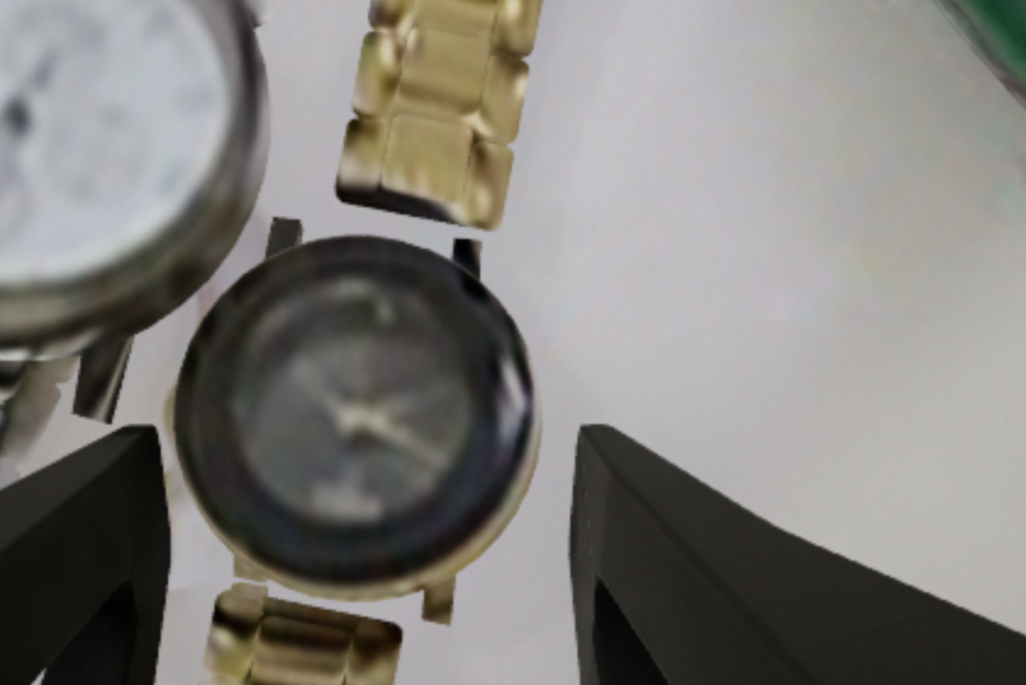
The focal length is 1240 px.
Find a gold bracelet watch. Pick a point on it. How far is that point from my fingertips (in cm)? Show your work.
Where the fingertips would meet: at (369, 485), depth ≈ 11.2 cm
Gold bracelet watch: at (378, 376), depth ≈ 10.6 cm
Ahead = object depth − fingertip depth = 10.6 − 11.2 = -0.6 cm
Right of the fingertips ≈ 0.1 cm
Down from the fingertips ≈ -1.0 cm
Distance = √(ahead² + right² + down²) = √((-0.6)² + 0.1² + (-1.0)²) = 1.2 cm
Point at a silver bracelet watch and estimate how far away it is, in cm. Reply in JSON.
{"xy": [49, 40], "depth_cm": 10.0}
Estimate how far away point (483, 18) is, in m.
0.113
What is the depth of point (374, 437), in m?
0.105
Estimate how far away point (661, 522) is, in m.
0.077
